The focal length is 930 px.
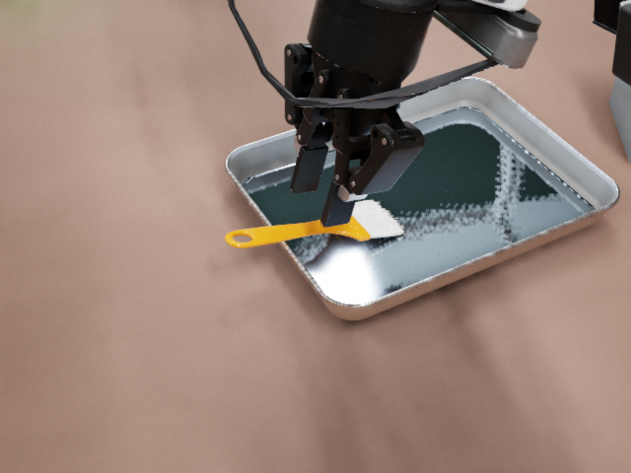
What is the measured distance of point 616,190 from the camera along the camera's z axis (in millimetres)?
721

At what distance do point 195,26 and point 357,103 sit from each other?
0.421m

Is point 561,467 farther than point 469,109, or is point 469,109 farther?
point 469,109

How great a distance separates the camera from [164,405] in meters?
0.603

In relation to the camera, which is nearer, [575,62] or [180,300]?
[180,300]

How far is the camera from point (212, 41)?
0.931m

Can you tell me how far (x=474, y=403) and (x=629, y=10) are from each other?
1.084 feet

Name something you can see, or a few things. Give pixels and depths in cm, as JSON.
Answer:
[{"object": "brush", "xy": [362, 229], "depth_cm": 70.4}]

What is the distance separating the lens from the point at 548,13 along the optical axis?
978 millimetres

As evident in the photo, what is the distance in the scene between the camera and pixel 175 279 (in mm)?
688

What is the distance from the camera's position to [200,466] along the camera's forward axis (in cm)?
56.9

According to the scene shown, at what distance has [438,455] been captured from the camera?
0.576 m

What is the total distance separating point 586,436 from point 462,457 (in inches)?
3.22

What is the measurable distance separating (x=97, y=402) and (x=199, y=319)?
95 mm

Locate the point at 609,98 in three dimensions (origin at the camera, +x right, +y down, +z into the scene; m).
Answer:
(0.274, -0.129, 0.863)

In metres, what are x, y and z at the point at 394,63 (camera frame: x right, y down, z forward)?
(0.050, -0.108, 0.578)

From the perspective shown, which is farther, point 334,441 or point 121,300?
point 121,300

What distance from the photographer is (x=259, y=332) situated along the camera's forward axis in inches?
25.56
